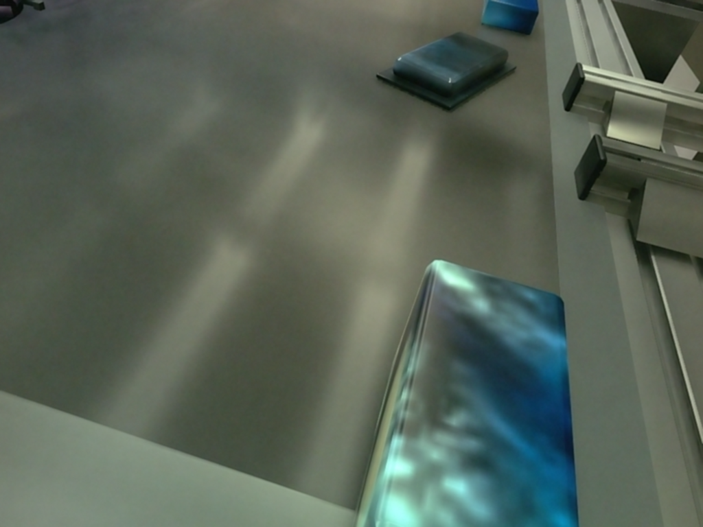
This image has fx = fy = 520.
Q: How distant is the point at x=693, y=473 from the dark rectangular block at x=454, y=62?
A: The segment joining the dark rectangular block at x=454, y=62 and the point at x=693, y=473 has a length of 28.3 cm.
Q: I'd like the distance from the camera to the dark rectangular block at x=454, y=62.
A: Along the camera's viewing axis, the dark rectangular block at x=454, y=62 is 36.2 cm out.
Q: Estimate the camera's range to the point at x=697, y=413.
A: From where the picture was taken, the point at x=697, y=413 is about 19.3 cm away.
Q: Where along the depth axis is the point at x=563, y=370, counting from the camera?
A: From where the picture was taken, the point at x=563, y=370 is about 12.5 cm away.
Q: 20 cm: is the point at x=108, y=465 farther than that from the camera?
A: No.
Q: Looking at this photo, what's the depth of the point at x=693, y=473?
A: The camera sees the point at x=693, y=473 at a depth of 18.5 cm.
